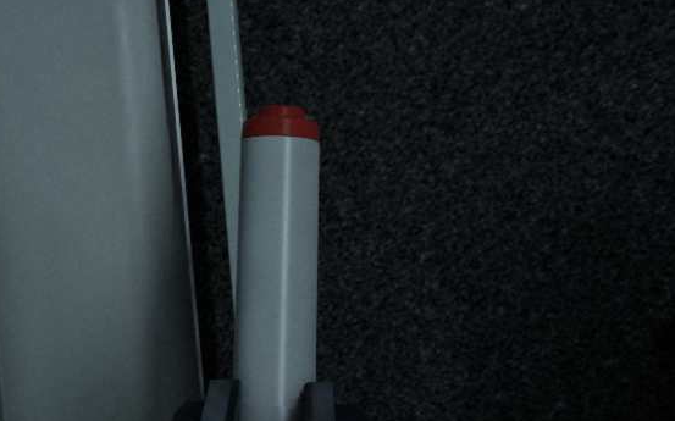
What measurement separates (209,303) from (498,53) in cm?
44.3

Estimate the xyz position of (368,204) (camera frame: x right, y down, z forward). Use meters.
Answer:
(0.035, -0.007, 0.925)

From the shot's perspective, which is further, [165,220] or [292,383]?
[165,220]

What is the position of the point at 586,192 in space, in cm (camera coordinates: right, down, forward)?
(27.9, -2.0, 90.1)

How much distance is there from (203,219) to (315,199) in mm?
785

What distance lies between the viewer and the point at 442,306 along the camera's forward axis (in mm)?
925

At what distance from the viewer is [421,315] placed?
0.93 metres

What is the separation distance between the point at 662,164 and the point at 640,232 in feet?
0.26

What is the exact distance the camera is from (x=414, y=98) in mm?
912

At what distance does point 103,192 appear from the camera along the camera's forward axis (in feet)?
0.88

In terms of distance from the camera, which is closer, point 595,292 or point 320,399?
point 320,399

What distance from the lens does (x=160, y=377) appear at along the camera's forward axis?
0.27 metres

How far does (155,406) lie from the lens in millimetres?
270

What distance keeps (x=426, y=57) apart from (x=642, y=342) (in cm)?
40.2

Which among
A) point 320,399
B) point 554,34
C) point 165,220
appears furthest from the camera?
point 554,34

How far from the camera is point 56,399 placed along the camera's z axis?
0.28 meters

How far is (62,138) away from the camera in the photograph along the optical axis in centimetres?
26.8
